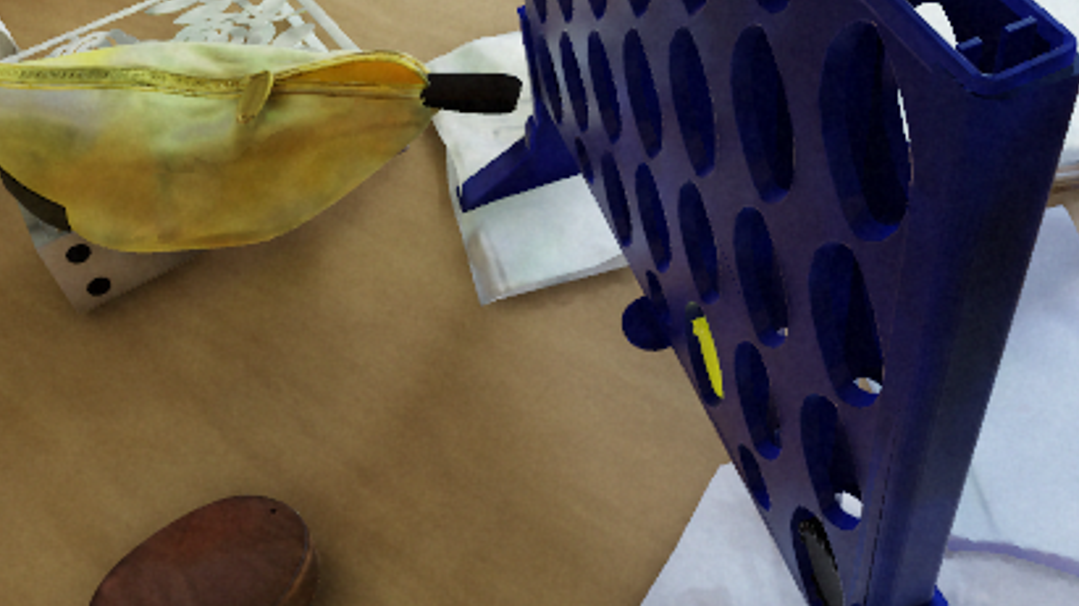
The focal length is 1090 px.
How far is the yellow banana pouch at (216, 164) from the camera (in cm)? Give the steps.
Actual size ≈ 8.7 cm
Opposite edges: (216, 41), (216, 245)
Apparent size = 245 − 41 = 204 px
Depth = focal length × actual size / apparent size = 1090 × 8.7 / 204 = 46.5 cm
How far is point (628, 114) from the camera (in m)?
0.312
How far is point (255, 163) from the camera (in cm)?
42.4
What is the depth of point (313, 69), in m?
0.432
